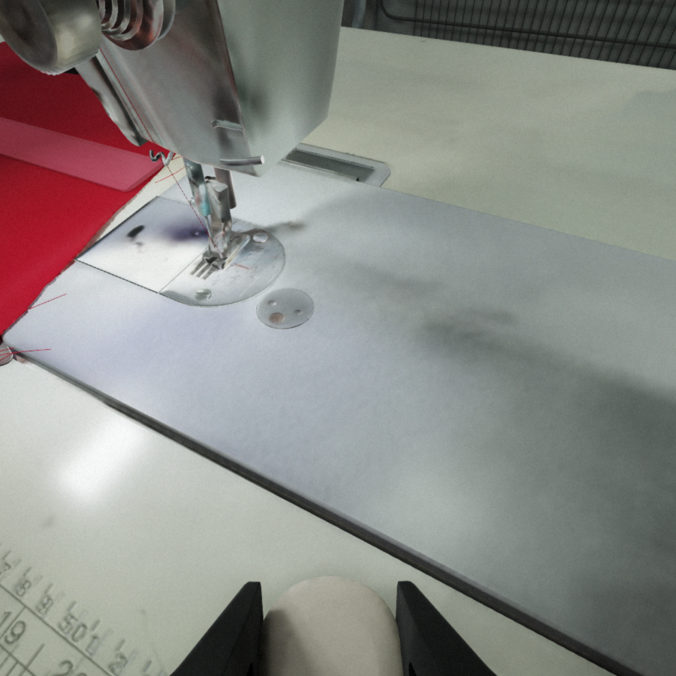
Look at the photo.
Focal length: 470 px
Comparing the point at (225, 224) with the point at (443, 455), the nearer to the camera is the point at (443, 455).
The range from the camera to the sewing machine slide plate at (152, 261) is 227 mm.
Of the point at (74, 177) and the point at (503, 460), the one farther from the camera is the point at (74, 177).
